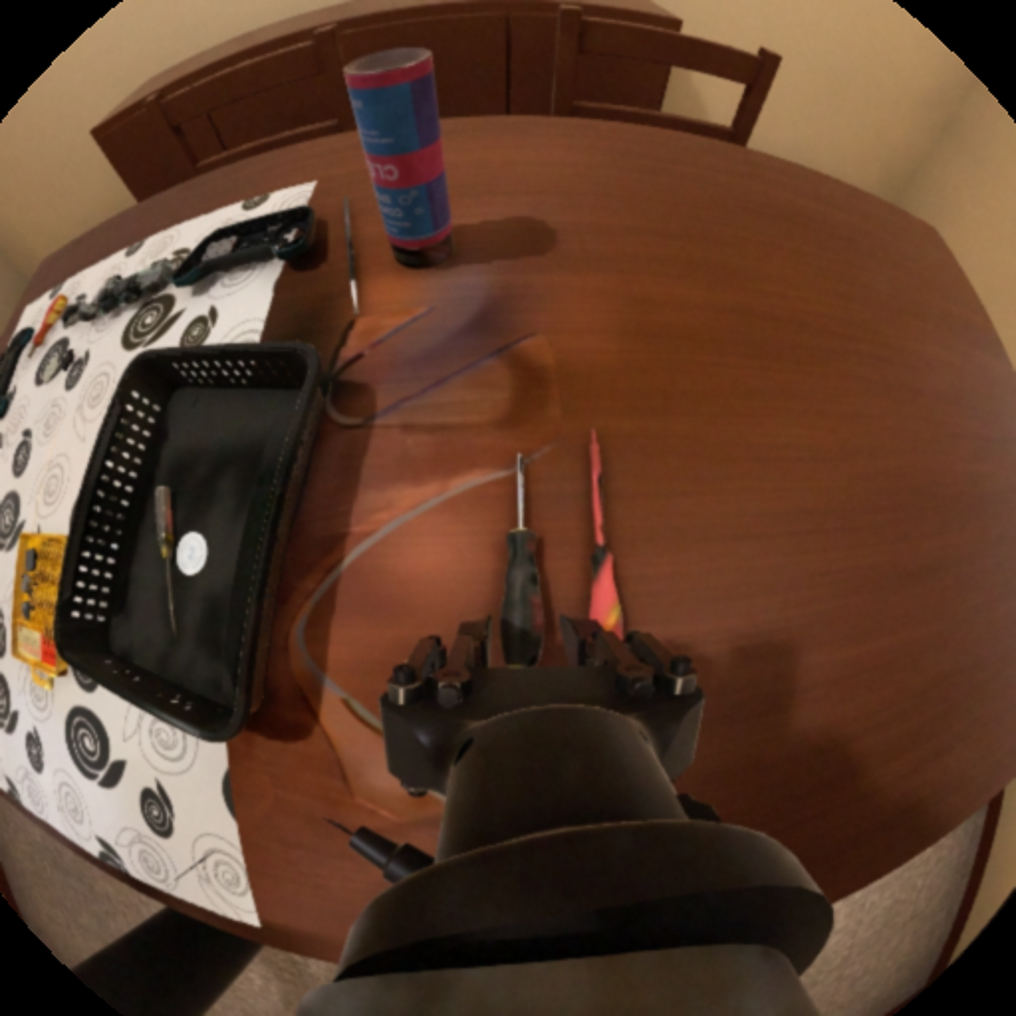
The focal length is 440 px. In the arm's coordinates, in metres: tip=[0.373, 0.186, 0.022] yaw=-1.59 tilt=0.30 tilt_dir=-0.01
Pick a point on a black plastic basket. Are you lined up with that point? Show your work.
Black plastic basket: at (233, 445)
Going straight down, the gripper lands at: (524, 621)
Error right in the picture ~ -0.207 m
Error up in the picture ~ 0.118 m
Picture right, in the arm's axes = (cos(yaw), sin(yaw)) = (cos(-1.59), sin(-1.59)) = (-0.019, -1.000)
Picture up, in the arm's axes = (-sin(yaw), cos(yaw)) = (1.000, -0.019)
Move = error right * picture right + error up * picture up = -0.207 * (-0.019, -1.000) + 0.118 * (1.000, -0.019) = (0.122, 0.205) m
Target = tip + move = (0.373, 0.186) + (0.122, 0.205) = (0.495, 0.391) m
Distance to move = sqrt(0.122**2 + 0.205**2) = 0.239 m
Lined up (within 0.02 m)? 0.239 >= 0.02, so no
